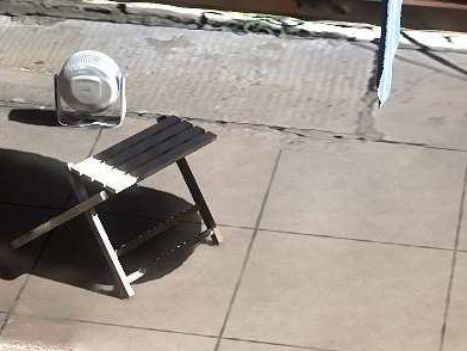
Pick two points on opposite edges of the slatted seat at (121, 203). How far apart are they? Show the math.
Actual span ≈ 31.6 cm
Opposite edges: (93, 155), (158, 265)
Span in pixels = √((158 − 93)² + (265 − 155)²) = 128 px
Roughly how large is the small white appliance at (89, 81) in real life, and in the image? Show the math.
Actual span ≈ 21.8 cm
Opposite edges: (89, 50), (89, 127)
Span in pixels = 127 − 50 = 77 px
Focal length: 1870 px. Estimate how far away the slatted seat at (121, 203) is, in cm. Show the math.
Depth = focal length × actual span ÷ span in pixels = 1870 × 31.6 ÷ 128 = 461.7 cm
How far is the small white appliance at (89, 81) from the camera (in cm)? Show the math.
Depth = focal length × actual span ÷ span in pixels = 1870 × 21.8 ÷ 77 = 529.4 cm
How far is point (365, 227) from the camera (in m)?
4.720
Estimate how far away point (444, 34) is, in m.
5.608
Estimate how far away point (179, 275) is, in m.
4.525
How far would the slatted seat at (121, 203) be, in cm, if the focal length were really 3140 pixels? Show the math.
Depth = focal length × actual span ÷ span in pixels = 3140 × 31.6 ÷ 128 = 775.2 cm
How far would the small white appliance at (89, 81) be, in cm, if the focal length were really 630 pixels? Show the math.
Depth = focal length × actual span ÷ span in pixels = 630 × 21.8 ÷ 77 = 178.4 cm
